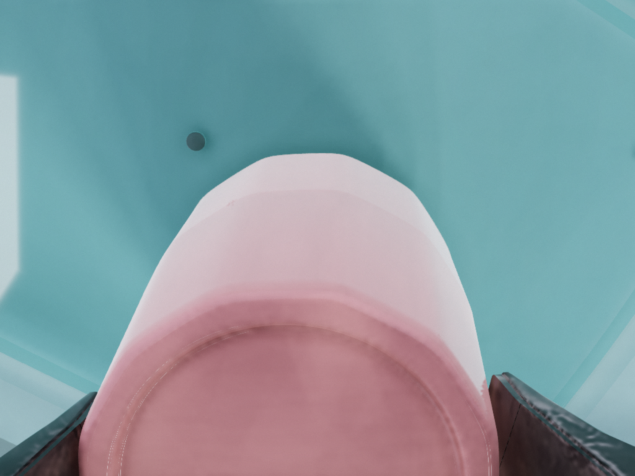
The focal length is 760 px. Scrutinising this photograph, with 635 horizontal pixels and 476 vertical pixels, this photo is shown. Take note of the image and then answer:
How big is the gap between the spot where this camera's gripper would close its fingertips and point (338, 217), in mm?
30

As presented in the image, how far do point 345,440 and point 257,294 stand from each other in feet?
0.088

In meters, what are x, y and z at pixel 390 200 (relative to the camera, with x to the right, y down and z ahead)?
(0.017, -0.009, 0.180)

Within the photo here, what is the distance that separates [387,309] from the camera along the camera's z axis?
0.367 ft

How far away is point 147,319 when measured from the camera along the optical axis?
0.119 meters

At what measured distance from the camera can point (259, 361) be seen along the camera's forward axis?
114 millimetres

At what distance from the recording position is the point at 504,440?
0.135m

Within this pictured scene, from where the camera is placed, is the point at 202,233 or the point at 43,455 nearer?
the point at 43,455

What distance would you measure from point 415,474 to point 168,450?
0.038 metres

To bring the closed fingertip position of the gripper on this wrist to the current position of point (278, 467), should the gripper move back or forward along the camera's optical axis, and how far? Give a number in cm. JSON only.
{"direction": "back", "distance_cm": 2.4}

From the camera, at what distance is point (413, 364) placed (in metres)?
0.111

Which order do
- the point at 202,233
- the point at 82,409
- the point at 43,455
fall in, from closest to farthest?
1. the point at 43,455
2. the point at 82,409
3. the point at 202,233

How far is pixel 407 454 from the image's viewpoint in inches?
4.57

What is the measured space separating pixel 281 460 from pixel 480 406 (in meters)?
0.031

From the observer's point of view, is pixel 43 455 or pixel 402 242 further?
pixel 402 242

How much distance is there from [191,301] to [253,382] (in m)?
0.015

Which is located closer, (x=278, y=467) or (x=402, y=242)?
(x=278, y=467)

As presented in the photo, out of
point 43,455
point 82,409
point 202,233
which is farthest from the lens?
point 202,233

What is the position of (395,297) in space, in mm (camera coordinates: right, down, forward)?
(12, 9, 118)

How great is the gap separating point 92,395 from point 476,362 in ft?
0.227

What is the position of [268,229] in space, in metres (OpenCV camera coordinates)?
(-0.009, -0.002, 0.138)

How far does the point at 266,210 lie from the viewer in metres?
0.150

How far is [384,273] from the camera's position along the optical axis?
4.95 inches

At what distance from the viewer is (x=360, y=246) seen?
0.133m

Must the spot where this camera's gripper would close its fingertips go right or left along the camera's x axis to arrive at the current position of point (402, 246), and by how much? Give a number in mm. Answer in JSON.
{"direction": "right", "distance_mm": 20}

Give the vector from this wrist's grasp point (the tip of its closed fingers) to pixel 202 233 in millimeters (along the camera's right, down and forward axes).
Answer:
(-20, -26, 12)
